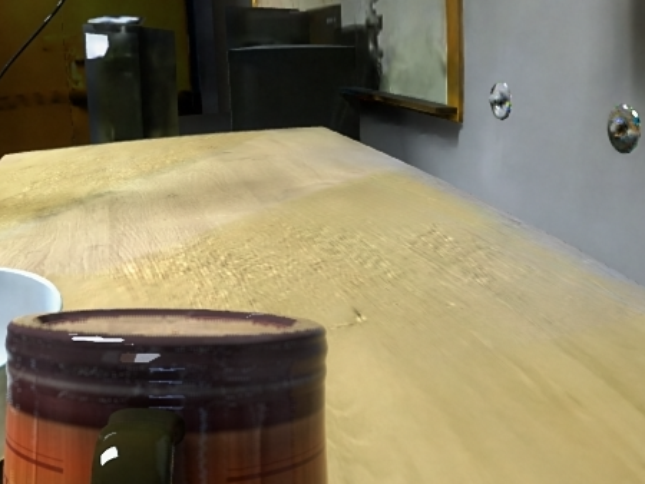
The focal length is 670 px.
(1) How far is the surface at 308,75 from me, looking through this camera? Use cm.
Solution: 198 centimeters, roughly.
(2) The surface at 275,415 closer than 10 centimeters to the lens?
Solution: No
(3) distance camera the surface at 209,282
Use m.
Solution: Somewhere near 0.52 meters.
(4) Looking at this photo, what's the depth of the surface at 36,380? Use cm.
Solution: Close to 14 centimeters.
